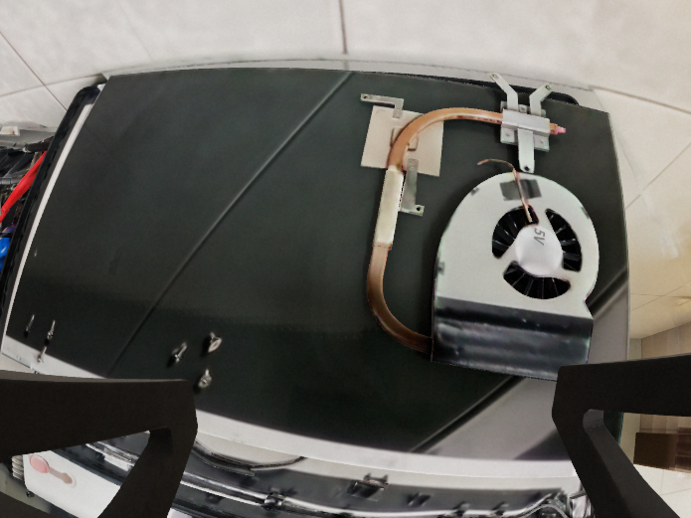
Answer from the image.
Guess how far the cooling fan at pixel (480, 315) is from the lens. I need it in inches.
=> Approximately 5.7 inches.
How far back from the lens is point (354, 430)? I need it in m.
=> Approximately 0.143 metres.
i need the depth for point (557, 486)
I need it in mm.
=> Approximately 133 millimetres.
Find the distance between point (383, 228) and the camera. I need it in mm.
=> Approximately 163 millimetres.
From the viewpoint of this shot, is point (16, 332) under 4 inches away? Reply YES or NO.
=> NO.
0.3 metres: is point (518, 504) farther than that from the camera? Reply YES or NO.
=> NO.
